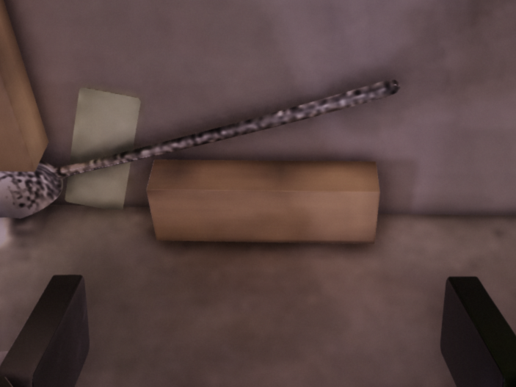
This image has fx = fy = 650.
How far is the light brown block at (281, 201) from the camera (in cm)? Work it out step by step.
Real size ≈ 7.5 cm
Endpoints: (148, 200), (378, 202)
Size in the image = √((378 − 148)² + (202 − 200)²) = 230 px
Depth = focal length × real size / size in the image = 650 × 7.5 / 230 = 21.2 cm
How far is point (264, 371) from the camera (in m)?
0.195
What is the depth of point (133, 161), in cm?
22.5
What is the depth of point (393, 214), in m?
0.233
